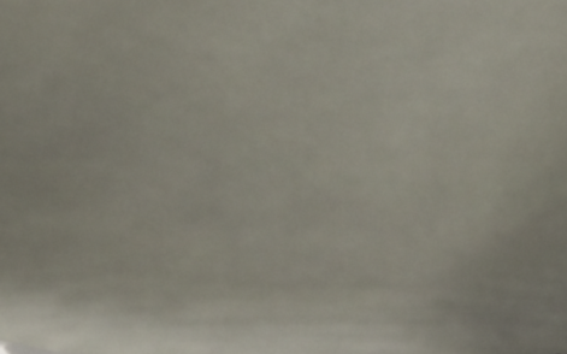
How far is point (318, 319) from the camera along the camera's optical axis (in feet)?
0.17

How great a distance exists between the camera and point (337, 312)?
51 millimetres

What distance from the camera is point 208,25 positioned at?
0.210 ft

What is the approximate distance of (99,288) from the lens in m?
0.05

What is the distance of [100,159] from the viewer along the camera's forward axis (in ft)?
0.18

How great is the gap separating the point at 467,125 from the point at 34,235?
0.058 ft

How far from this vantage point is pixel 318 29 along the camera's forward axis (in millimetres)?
64

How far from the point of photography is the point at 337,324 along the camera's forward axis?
51 mm

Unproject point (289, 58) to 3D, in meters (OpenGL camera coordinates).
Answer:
(0.000, 0.005, -0.062)

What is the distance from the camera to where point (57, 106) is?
0.06 meters

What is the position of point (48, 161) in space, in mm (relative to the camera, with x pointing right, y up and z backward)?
(-9, 1, -55)

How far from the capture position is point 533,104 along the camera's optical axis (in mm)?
58

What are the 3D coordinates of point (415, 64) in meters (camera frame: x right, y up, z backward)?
(0.006, 0.005, -0.061)
